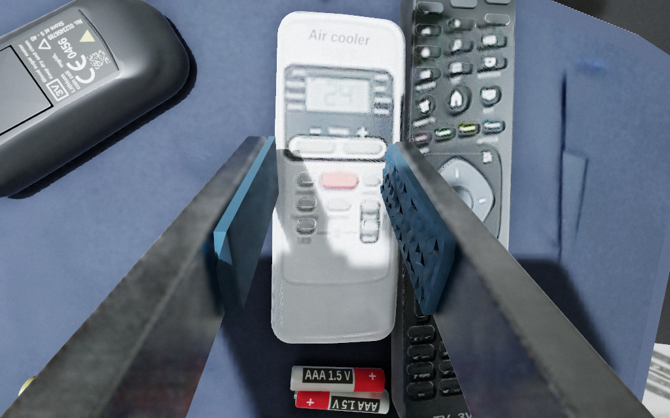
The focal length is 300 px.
Fingertips: closer than 100 millimetres to the black glucose meter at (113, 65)?
A: No B: Yes
B

Tell me how to nudge the arm so it's aiming right at the point at (50, 247).
A: right 118 millimetres / up 39 millimetres B: right 118 millimetres / down 39 millimetres C: left 118 millimetres / down 39 millimetres D: left 118 millimetres / up 39 millimetres
C

Would the gripper still be short of the point at (122, 138) after advancing 20 millimetres in the direction it points?
A: No B: Yes
B

Is the closest approach of the TCP's axis to the point at (122, 138) within 50 millimetres?
A: Yes B: No
B

